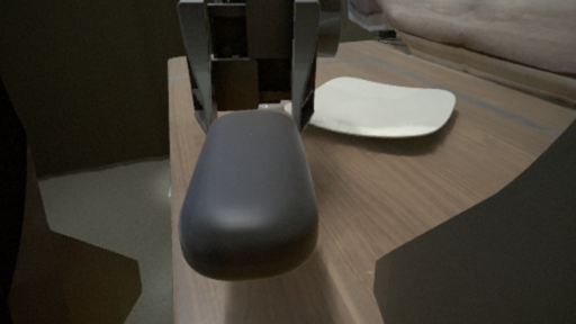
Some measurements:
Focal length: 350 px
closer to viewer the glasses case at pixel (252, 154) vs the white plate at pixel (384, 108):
the glasses case
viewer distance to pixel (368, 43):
101.2 centimetres
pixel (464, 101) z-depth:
55.9 centimetres
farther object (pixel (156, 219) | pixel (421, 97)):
pixel (156, 219)
